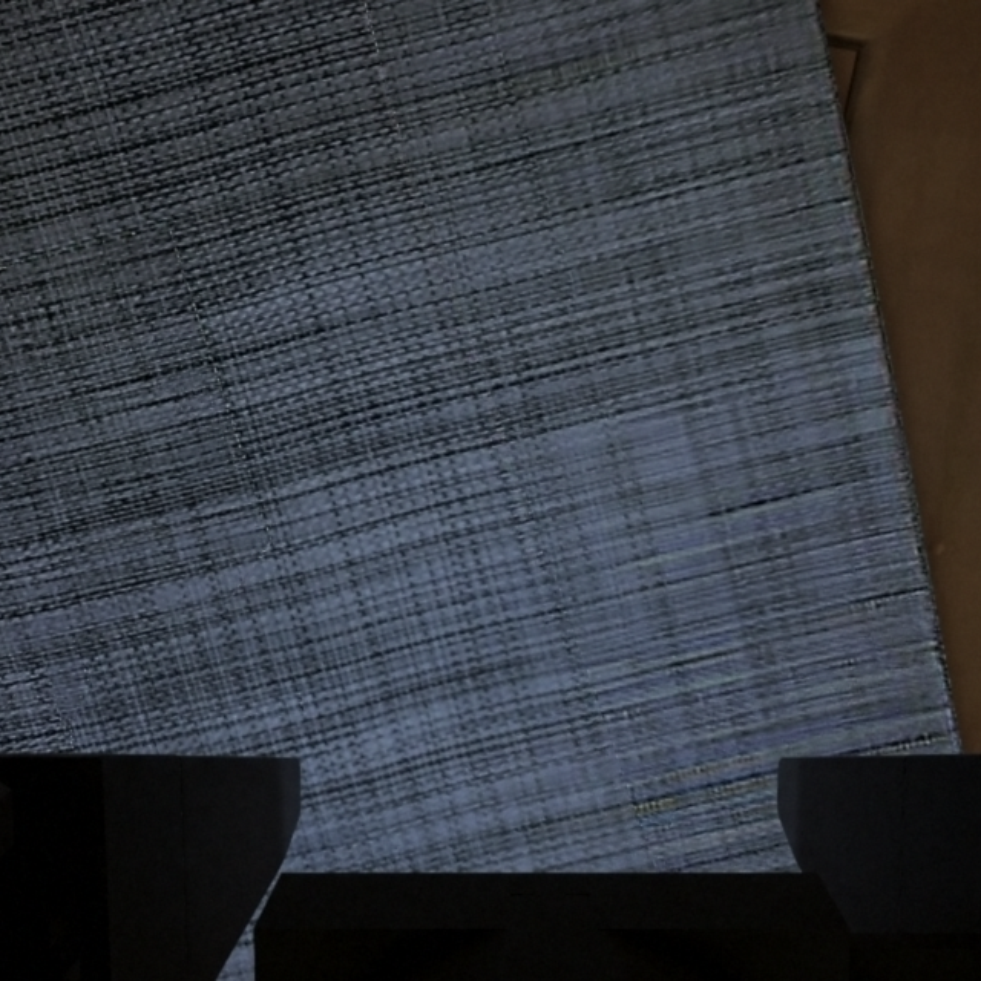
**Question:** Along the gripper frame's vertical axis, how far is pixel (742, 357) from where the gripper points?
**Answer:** Up: 7.7 centimeters.

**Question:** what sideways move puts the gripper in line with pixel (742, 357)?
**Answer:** Right: 5.5 centimeters.

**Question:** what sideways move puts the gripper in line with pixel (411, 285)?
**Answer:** Left: 3.3 centimeters.

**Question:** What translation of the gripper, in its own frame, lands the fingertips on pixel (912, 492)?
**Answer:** Right: 10.1 centimeters, up: 4.1 centimeters and forward: 10.2 centimeters.

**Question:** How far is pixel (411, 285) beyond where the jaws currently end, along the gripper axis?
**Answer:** Around 10.0 centimeters.

